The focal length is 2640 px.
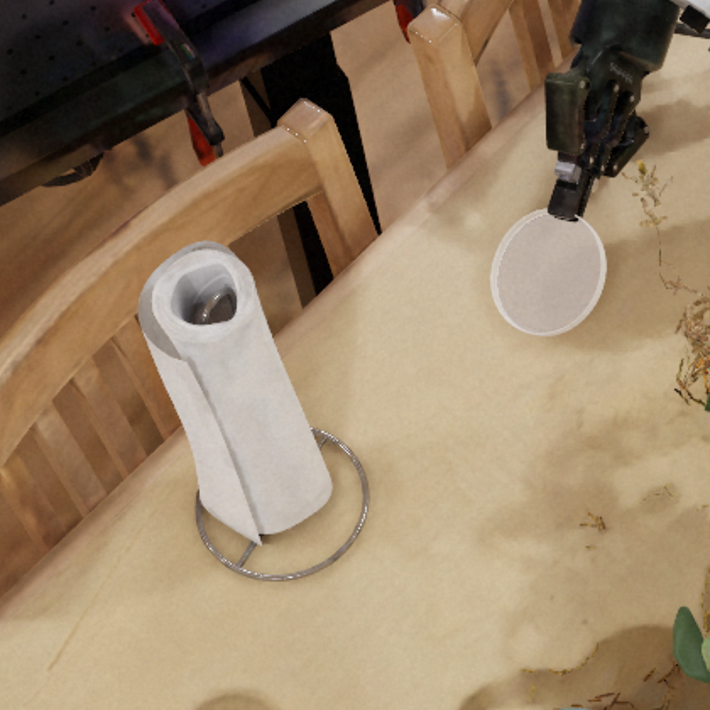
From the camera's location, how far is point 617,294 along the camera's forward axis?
77.76 inches

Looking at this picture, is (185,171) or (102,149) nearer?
(102,149)

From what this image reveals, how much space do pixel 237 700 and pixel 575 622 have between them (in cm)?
24.3

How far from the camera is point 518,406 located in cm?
193.7

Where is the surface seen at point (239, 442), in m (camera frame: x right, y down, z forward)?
(-0.078, 0.059, 1.784)

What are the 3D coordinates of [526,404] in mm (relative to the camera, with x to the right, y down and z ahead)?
(126, 37, 1937)

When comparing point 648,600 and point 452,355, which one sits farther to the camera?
point 452,355

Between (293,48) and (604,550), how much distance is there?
1.703 ft

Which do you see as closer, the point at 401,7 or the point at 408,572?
the point at 408,572

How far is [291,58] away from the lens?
7.388 feet

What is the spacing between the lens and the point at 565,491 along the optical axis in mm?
1896

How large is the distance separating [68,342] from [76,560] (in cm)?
15.8

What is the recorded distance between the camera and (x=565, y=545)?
1.874m

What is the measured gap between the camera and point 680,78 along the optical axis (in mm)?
2069

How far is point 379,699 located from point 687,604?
225 millimetres

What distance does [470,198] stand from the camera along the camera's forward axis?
2036 millimetres

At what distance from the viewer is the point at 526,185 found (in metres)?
2.036
